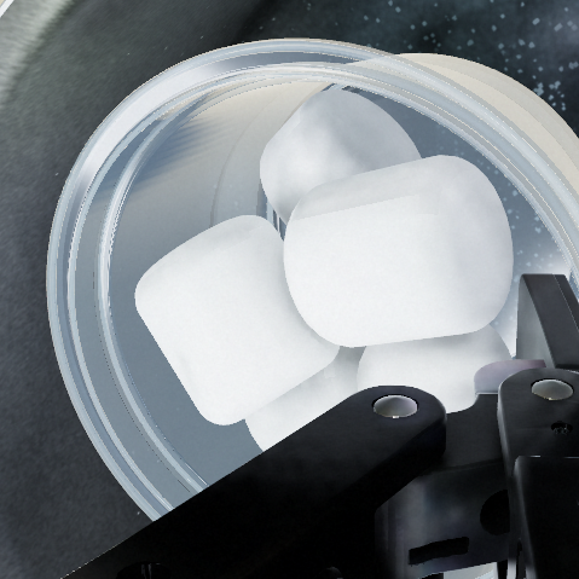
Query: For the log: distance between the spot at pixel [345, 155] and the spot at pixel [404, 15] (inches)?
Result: 1.6 in
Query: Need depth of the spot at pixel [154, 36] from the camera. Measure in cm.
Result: 17.2 cm
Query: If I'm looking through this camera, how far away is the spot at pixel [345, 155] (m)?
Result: 0.173 m
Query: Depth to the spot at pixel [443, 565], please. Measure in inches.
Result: 4.8 in
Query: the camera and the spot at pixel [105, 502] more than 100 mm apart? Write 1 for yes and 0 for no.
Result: 1
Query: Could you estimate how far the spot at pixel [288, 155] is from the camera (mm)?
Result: 179 mm
